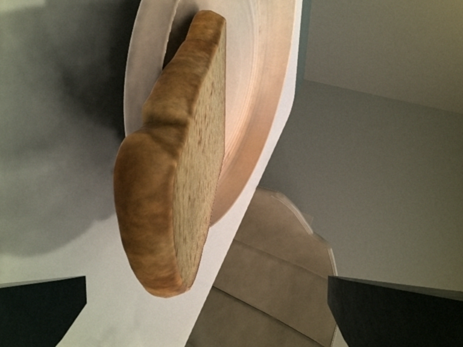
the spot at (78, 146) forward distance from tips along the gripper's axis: 5 centimetres
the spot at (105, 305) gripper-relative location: 8 centimetres to the left, 7 centimetres down, 11 centimetres forward
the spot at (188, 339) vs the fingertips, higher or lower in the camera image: lower
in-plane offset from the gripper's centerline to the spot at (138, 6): 4 centimetres to the left, 12 centimetres up
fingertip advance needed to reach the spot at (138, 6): 6 centimetres
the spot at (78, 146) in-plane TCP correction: 7 centimetres to the left, 5 centimetres up
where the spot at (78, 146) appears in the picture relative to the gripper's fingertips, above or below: above
